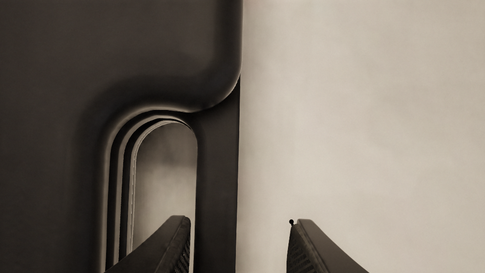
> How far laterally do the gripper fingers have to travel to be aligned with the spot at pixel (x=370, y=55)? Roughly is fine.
0.06 m right.
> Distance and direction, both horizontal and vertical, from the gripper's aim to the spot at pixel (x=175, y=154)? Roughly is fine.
0.03 m left, 0.01 m up.
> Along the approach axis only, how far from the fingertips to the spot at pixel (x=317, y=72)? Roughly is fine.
0.06 m.
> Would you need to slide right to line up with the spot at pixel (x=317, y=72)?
Yes.
